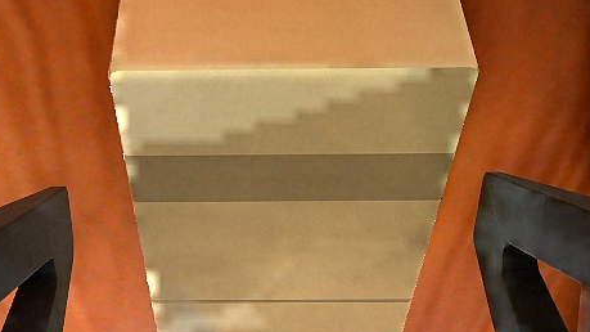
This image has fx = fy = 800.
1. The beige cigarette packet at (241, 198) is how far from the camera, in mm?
132 mm
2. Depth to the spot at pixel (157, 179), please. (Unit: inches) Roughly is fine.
5 in
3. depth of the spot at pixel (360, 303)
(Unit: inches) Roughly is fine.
6 in
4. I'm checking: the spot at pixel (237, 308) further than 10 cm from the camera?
yes
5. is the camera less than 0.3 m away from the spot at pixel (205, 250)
yes
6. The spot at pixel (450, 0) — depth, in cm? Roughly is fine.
12 cm
